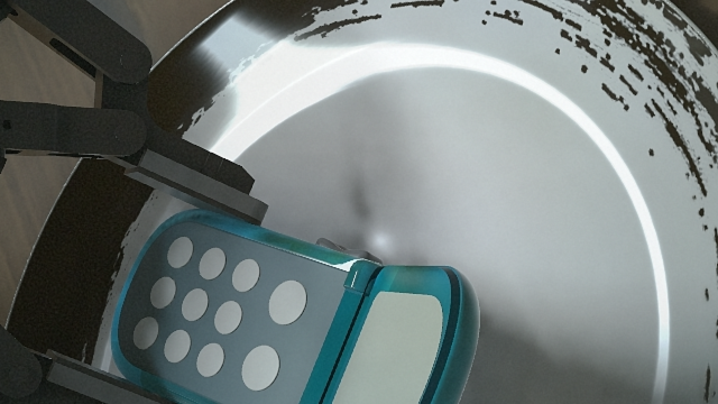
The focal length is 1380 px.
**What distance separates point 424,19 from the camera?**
40.5 centimetres

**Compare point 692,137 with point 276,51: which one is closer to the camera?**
point 692,137

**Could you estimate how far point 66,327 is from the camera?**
44.4 centimetres

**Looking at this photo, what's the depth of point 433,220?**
38.3 centimetres

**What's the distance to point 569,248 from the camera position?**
35.6 centimetres

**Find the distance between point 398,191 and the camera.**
39.4 centimetres

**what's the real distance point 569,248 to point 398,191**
5.9 centimetres

